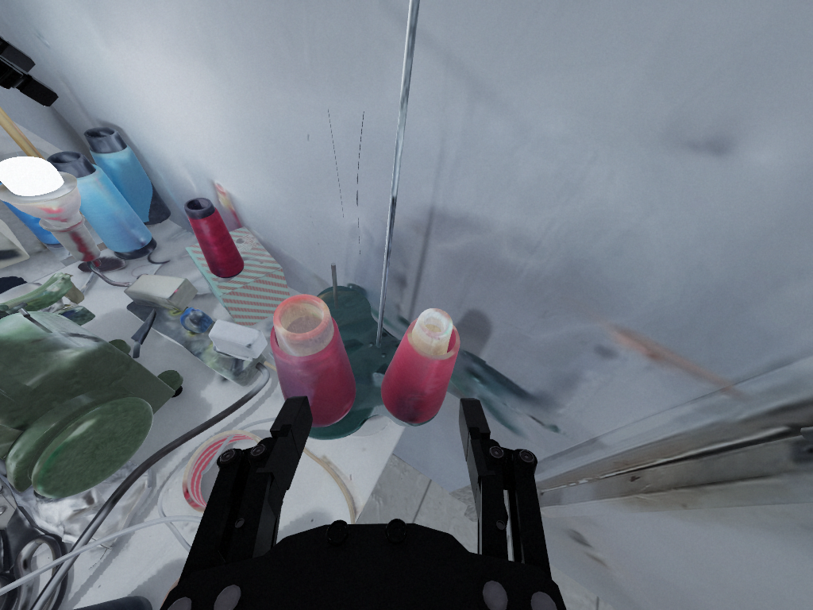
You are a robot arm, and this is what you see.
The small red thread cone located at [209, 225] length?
About 11.7 centimetres

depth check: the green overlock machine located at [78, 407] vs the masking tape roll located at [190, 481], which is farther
The masking tape roll

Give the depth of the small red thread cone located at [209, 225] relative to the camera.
About 37.9 centimetres

